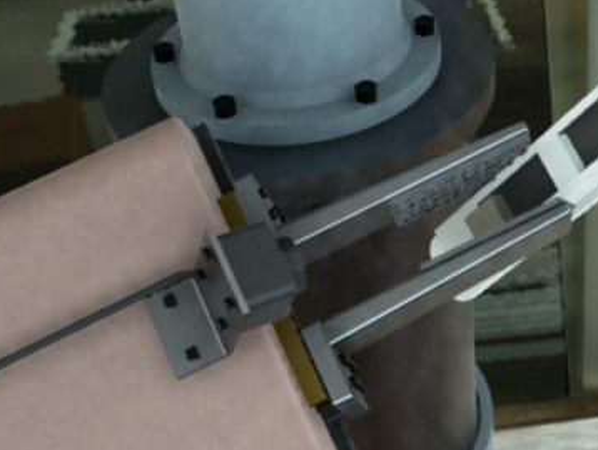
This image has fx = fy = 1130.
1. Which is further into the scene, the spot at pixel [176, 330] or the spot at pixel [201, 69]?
the spot at pixel [201, 69]
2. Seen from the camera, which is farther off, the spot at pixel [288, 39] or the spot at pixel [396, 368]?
the spot at pixel [396, 368]
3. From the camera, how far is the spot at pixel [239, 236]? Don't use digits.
thirty-two centimetres
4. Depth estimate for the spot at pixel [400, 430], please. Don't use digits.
fifty-nine centimetres
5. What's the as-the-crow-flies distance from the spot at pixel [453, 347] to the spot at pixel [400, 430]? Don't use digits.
five centimetres
